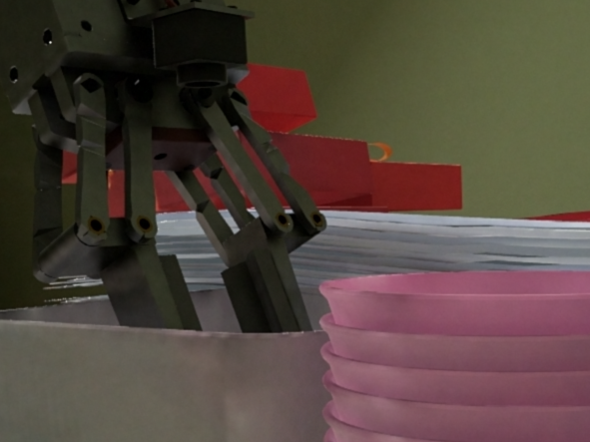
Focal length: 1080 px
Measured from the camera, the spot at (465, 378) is 0.186 m away.
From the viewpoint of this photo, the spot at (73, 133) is 0.374 m away.
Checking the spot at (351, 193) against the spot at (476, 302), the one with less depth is the spot at (476, 302).
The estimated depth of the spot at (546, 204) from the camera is 2.269 m.
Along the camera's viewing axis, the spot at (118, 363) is 0.285 m out.
